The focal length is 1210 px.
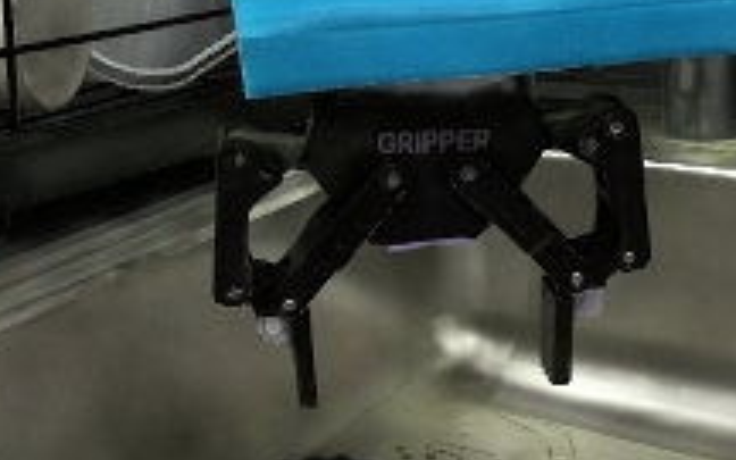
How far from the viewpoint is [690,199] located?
22.64 inches

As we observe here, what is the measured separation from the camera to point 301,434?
575 mm

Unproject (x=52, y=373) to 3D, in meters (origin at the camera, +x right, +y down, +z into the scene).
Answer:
(-0.119, 0.054, 0.446)

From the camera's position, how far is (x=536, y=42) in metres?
0.305

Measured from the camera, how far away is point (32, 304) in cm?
43.6

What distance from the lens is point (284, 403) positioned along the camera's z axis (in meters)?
0.574

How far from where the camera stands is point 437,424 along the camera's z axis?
2.001 ft

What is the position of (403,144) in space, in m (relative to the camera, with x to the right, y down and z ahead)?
(0.012, -0.028, 0.402)

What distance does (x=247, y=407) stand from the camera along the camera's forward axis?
55.2 centimetres

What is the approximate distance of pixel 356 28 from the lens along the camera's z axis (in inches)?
11.68

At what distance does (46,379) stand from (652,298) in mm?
305

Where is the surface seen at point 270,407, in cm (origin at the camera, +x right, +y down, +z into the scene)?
(-4.6, 8.4, 56.6)

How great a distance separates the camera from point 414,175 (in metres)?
0.407

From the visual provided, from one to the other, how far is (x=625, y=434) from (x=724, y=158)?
140 millimetres
